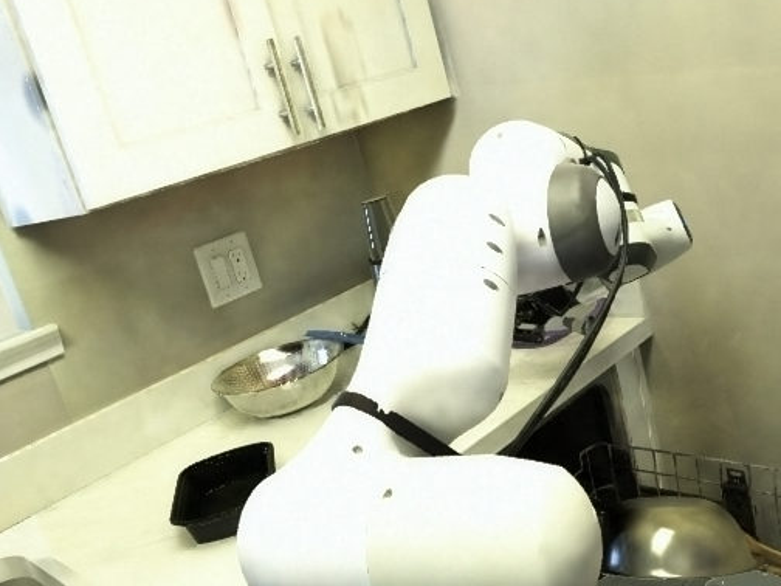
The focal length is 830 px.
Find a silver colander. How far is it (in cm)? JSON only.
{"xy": [253, 383], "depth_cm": 165.9}
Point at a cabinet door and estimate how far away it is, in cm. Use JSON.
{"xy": [378, 25], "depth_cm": 149.6}
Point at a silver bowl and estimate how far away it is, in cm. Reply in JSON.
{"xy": [662, 529], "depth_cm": 125.0}
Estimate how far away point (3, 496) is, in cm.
138.0
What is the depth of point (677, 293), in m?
1.455
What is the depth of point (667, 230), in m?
1.099
